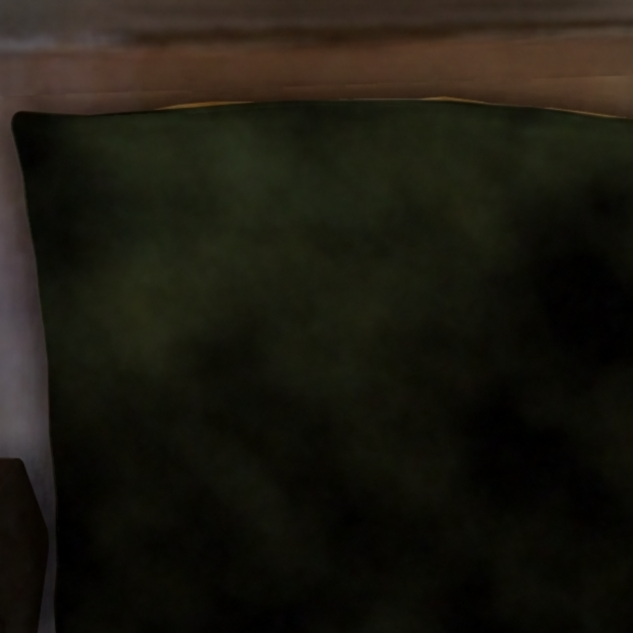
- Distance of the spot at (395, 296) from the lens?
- 110 millimetres
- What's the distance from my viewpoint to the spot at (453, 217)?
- 109 millimetres
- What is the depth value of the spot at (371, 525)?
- 113 millimetres
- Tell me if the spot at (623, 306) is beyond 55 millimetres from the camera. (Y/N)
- Y
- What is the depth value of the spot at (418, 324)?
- 111 millimetres
